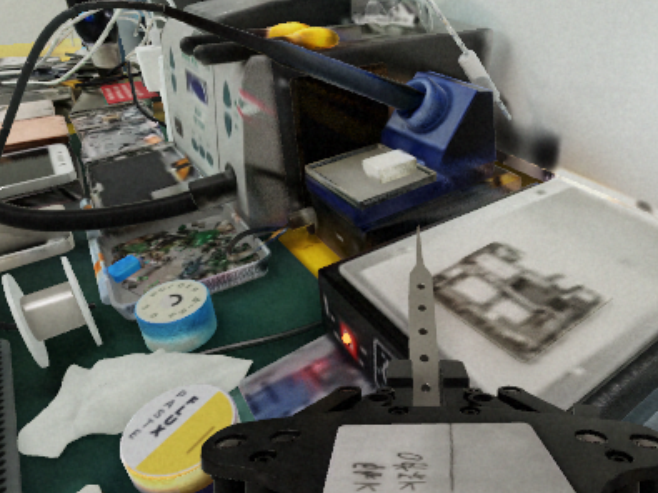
Operator: Less than 500 millimeters between the lens and the soldering iron stand tray at (365, 195)? Answer yes or no.
Robot: Yes
Operator: The point at (314, 104) and the point at (49, 112): which is further from the camera?
Robot: Probably the point at (49, 112).
Operator: Quick one: the point at (109, 95) nearer the lens than the point at (530, 475)? Answer yes or no.
Robot: No
